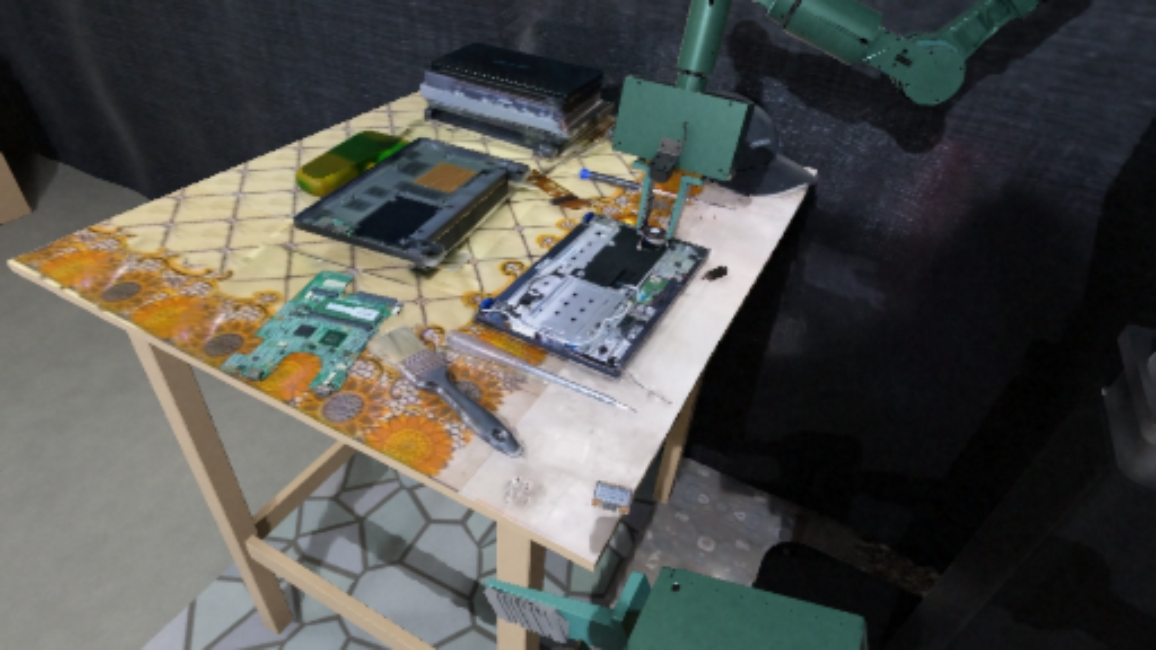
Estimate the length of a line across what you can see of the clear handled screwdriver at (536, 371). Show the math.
True size ≈ 20.7 cm
Endpoints: (445, 335), (638, 412)
Apparent size = √((638 − 445)² + (412 − 335)²) = 208 px
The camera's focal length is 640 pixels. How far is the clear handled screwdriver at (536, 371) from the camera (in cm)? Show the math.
Depth = focal length × true size / apparent size = 640 × 20.7 / 208 = 63.7 cm
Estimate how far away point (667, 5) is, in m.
1.082
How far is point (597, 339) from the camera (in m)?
0.673
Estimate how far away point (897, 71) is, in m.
0.731
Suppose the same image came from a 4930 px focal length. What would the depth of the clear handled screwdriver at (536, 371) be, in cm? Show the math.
Depth = focal length × true size / apparent size = 4930 × 20.7 / 208 = 490.6 cm
